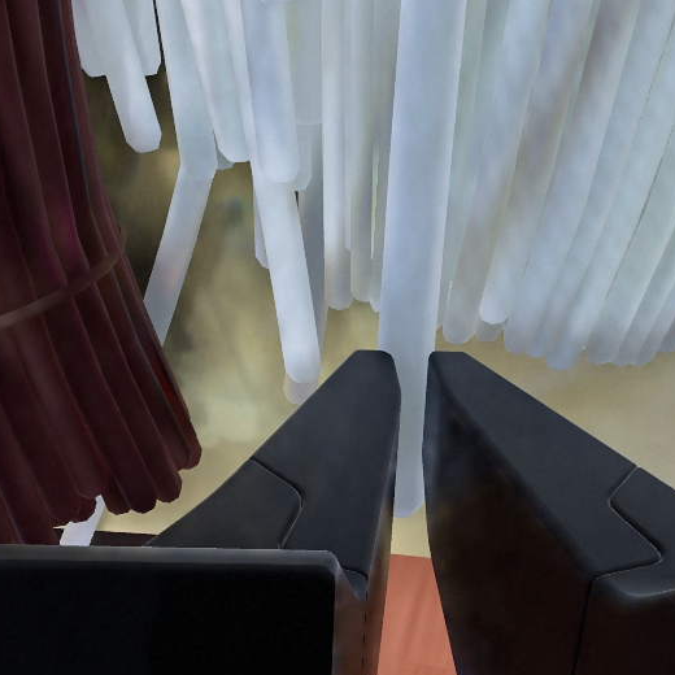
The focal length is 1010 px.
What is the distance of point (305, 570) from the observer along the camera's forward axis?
0.035 metres

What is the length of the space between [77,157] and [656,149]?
0.080 metres

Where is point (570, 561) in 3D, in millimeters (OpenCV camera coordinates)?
(15, 14, 63)

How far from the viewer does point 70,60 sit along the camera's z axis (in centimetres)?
14.4

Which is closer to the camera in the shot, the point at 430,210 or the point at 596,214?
the point at 430,210

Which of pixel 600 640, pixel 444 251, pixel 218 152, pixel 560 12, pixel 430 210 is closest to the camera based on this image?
pixel 600 640

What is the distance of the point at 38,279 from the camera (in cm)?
14.6

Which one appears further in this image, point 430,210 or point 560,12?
point 560,12

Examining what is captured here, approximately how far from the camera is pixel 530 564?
71mm

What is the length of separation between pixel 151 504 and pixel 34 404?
0.082 feet

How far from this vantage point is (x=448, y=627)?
0.310 ft

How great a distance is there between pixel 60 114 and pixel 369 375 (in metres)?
0.072

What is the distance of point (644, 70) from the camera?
122 millimetres

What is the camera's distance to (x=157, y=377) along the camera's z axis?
16.8 cm

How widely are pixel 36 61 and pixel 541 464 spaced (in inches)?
3.64

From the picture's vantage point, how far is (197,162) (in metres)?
0.163

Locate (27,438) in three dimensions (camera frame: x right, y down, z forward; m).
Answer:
(-0.046, 0.015, 0.151)
